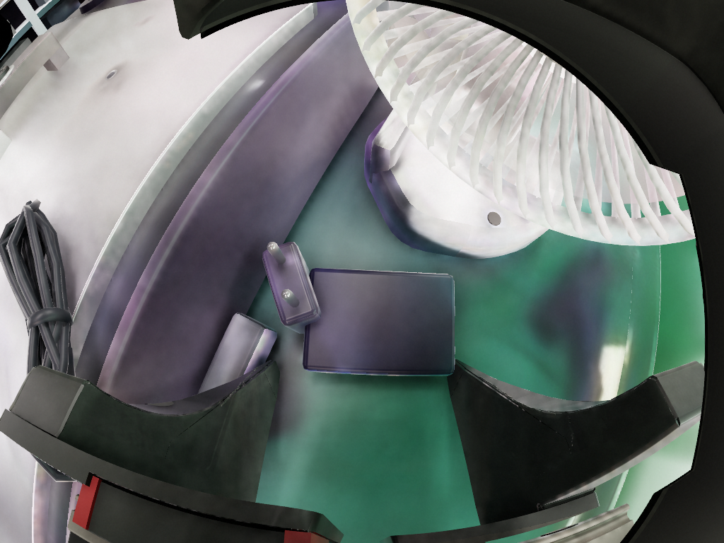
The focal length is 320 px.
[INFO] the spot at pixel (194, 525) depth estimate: 23 mm
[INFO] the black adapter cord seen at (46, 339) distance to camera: 52 mm
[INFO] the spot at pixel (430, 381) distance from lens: 151 mm
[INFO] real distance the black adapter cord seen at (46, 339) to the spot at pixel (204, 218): 63 mm
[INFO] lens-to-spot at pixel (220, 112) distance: 95 mm
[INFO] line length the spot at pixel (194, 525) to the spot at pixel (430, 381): 141 mm
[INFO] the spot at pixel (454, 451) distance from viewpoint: 140 mm
